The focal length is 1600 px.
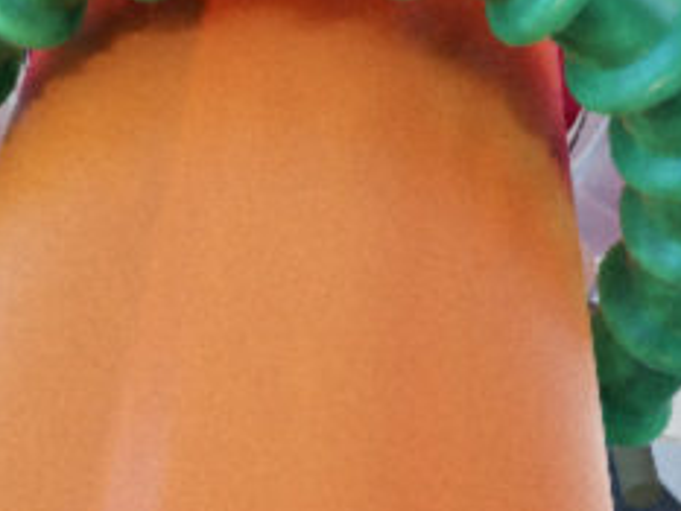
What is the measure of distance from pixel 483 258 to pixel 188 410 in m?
0.020

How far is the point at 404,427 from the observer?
0.234 feet

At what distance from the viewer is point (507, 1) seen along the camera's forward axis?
0.293ft

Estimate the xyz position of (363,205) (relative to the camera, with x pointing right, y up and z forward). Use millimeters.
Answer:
(1, 3, 81)

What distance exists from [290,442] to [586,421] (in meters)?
0.021

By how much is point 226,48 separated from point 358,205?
1.5 cm

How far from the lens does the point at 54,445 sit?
0.070m

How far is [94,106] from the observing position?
9.0cm

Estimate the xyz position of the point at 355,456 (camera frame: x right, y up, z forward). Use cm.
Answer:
(0.1, -0.9, 6.9)

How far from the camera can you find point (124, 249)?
79 mm

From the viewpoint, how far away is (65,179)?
0.281 ft

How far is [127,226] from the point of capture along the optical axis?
0.080 metres

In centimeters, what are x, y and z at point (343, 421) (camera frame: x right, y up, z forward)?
(0.0, -0.7, 7.0)

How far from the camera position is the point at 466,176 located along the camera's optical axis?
86 mm

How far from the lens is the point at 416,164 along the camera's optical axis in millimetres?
85
